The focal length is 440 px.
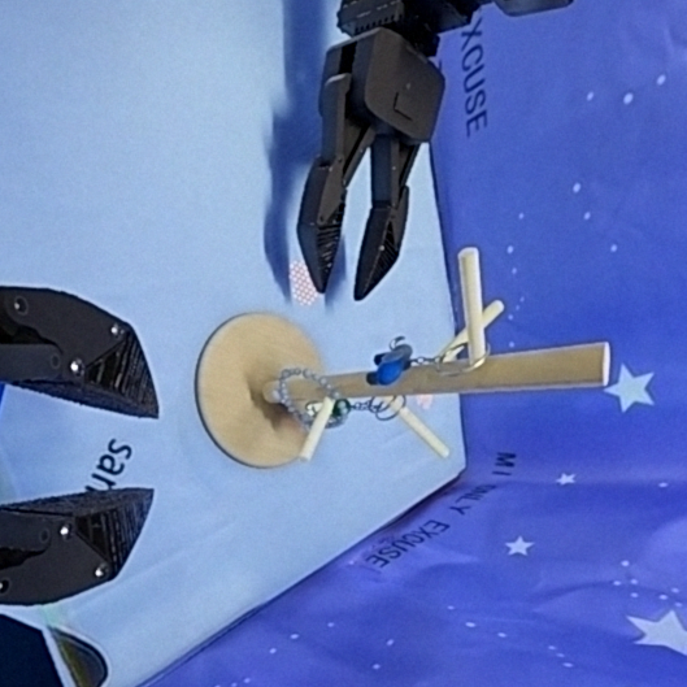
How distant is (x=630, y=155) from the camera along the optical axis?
462 mm

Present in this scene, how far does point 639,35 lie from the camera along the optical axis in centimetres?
45.4

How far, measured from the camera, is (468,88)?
585 mm

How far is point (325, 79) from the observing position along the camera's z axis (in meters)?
0.407

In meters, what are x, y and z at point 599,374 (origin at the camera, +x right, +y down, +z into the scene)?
(0.109, 0.024, 0.203)

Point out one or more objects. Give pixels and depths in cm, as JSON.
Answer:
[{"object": "elephant charm keychain", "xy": [399, 353], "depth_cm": 27.9}]

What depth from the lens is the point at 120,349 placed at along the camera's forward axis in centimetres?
14.5

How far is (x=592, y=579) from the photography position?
1.094 ft

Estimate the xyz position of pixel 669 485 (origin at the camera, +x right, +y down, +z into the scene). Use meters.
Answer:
(0.313, 0.157, 0.429)

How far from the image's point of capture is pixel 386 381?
0.907ft

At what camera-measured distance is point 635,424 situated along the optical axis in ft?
1.578
